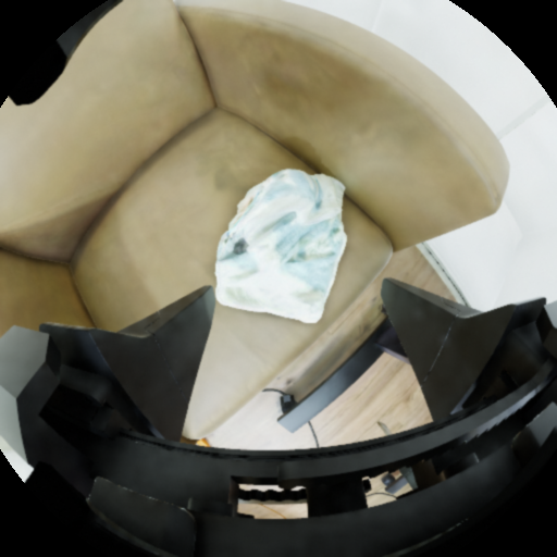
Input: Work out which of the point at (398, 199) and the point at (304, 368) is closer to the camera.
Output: point at (398, 199)
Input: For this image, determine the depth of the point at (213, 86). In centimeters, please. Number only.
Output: 36.3
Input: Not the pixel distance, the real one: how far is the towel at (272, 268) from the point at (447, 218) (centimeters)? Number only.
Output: 24.5
